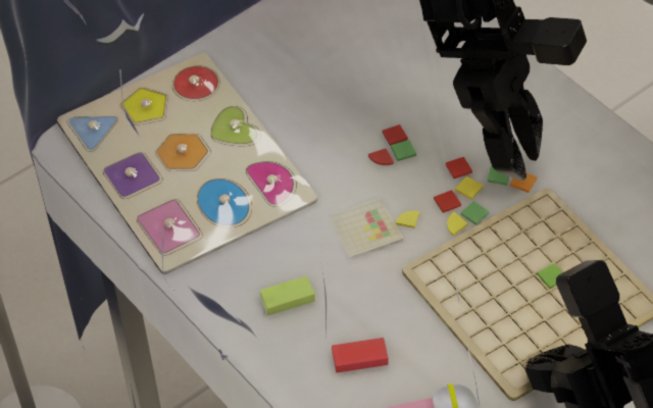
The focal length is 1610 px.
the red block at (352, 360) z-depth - 5.9 ft
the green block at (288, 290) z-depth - 6.1 ft
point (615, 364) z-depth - 5.3 ft
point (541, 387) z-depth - 5.6 ft
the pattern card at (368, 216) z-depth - 6.3 ft
